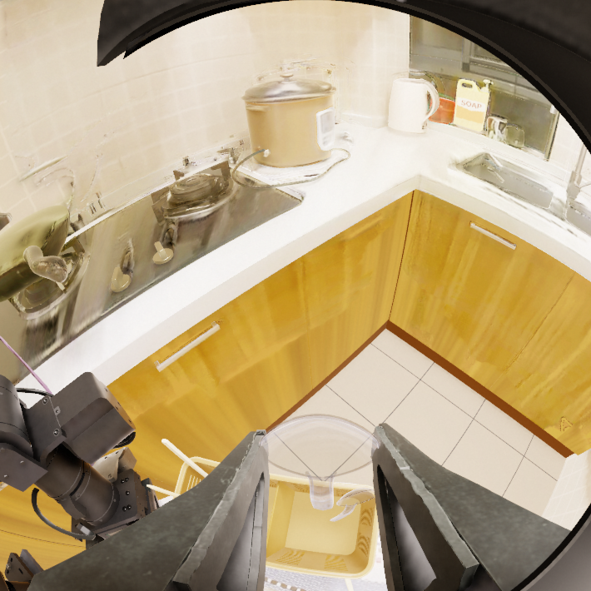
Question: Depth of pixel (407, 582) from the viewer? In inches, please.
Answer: Its depth is about 2.0 inches.

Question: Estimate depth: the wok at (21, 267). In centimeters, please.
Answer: It's 38.5 centimeters away.

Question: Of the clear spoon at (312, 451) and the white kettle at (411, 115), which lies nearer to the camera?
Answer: That's the clear spoon.

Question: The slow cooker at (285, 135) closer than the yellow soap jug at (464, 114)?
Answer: yes

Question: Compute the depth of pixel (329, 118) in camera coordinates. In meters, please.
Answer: 0.762 meters from the camera.

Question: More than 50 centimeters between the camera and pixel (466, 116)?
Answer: yes

